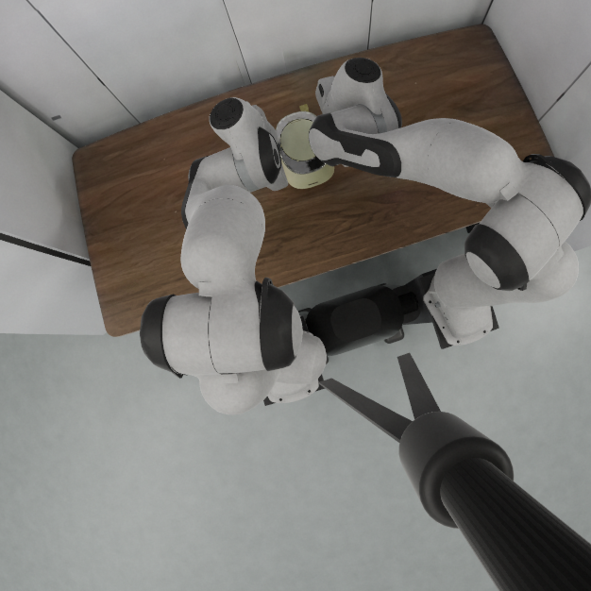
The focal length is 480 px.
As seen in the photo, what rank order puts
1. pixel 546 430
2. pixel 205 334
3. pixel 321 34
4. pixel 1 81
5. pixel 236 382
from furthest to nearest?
pixel 546 430, pixel 321 34, pixel 1 81, pixel 236 382, pixel 205 334

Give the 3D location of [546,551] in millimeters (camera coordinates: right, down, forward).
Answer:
(76, 81, 121)

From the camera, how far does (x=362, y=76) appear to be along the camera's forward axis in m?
0.808

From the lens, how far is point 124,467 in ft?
6.600

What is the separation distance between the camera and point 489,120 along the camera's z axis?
1.244m

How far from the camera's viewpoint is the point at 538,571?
115mm

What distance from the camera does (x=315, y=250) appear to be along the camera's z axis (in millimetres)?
1257

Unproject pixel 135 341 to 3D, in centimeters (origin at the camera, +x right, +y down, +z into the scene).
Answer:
(-70.4, 20.9, 204.8)

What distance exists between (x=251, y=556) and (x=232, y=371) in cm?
170.3

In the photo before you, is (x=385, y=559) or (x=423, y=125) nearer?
(x=423, y=125)

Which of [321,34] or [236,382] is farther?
[321,34]

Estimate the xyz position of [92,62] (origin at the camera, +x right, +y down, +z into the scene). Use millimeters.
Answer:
(-537, -599, 1082)

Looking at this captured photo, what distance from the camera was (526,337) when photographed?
6.283 feet

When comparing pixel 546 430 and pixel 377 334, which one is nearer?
pixel 377 334

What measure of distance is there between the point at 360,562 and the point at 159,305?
179.5 centimetres

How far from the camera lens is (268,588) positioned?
1922 mm

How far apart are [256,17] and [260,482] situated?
1.750m

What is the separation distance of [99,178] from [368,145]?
92.4 centimetres

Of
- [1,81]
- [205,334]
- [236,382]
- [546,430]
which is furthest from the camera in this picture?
[546,430]

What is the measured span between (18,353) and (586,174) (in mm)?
2431

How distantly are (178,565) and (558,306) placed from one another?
2068 millimetres

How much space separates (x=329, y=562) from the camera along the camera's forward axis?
191.1 centimetres

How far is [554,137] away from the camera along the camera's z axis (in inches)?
46.51
